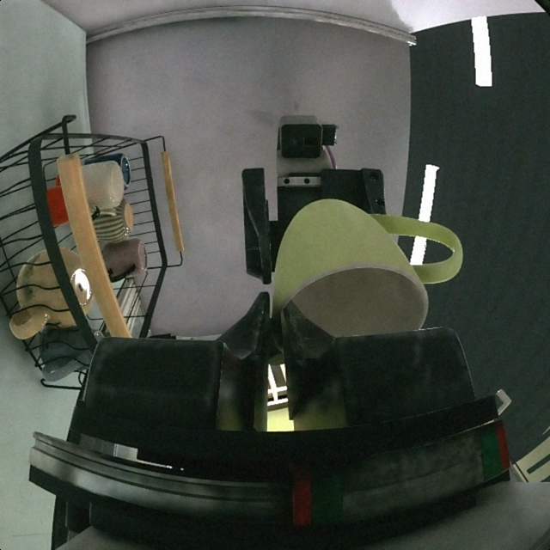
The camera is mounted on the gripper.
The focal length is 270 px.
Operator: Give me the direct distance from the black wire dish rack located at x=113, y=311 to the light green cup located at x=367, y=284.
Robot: About 208 millimetres
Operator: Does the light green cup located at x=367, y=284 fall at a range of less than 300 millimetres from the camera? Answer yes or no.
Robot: Yes
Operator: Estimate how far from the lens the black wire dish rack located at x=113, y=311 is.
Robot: About 199 millimetres
